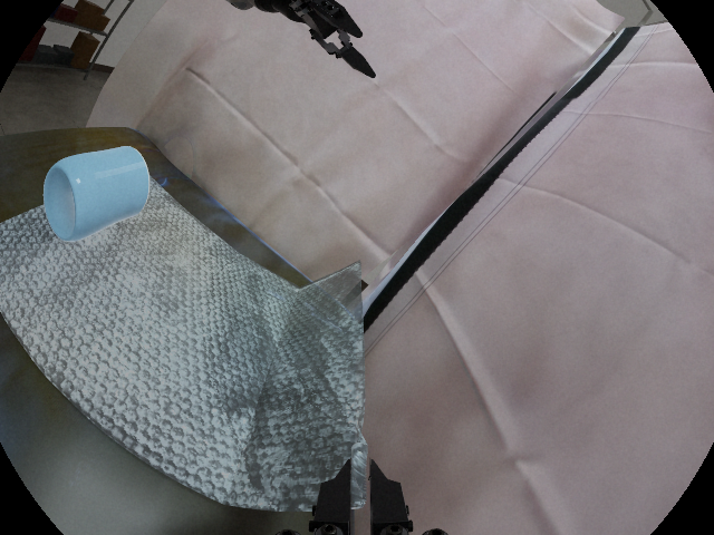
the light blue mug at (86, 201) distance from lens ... 13.8cm.
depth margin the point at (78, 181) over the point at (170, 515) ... 3.5cm.
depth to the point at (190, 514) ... 10.3cm.
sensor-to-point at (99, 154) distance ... 15.5cm.
